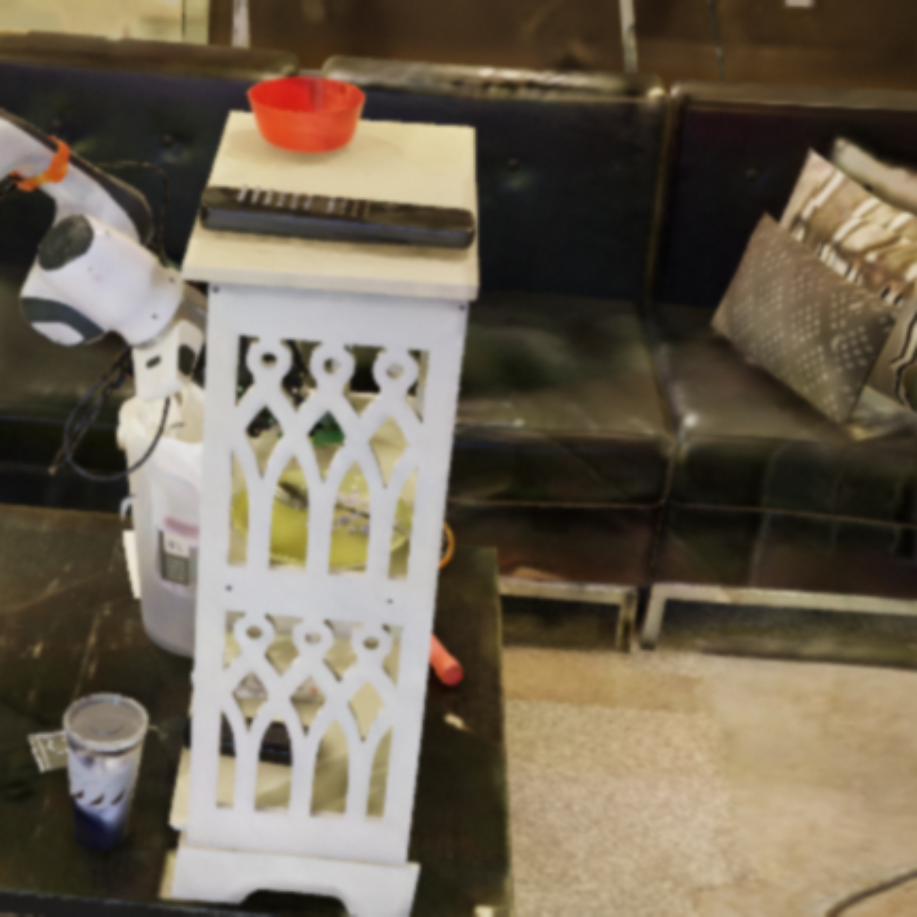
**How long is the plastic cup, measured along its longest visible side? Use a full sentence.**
A ruler laid along the plastic cup would read about 0.6 ft.

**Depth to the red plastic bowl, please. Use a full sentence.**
From the look of it, the red plastic bowl is 6.8 ft from the camera.

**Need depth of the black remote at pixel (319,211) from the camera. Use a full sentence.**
The estimated depth of the black remote at pixel (319,211) from the camera is 6.0 ft.

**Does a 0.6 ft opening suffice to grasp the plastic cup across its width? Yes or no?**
Yes

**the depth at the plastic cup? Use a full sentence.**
The plastic cup has a depth from the camera of 6.9 ft.

